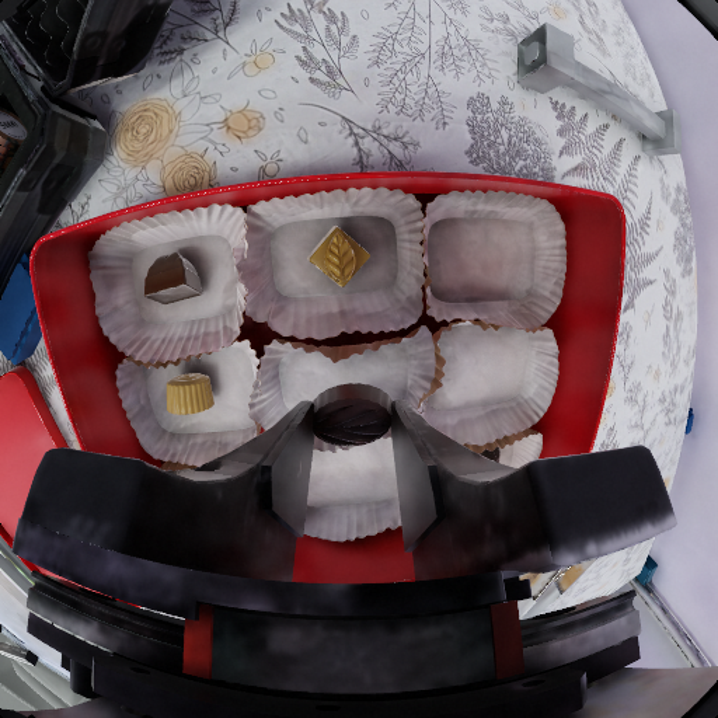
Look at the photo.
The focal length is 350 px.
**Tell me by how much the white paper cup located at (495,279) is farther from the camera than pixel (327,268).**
0.03 m

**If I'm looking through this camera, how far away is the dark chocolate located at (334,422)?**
0.14 m

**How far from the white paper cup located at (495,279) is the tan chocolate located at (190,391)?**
0.17 m

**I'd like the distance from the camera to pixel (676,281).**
0.20 m

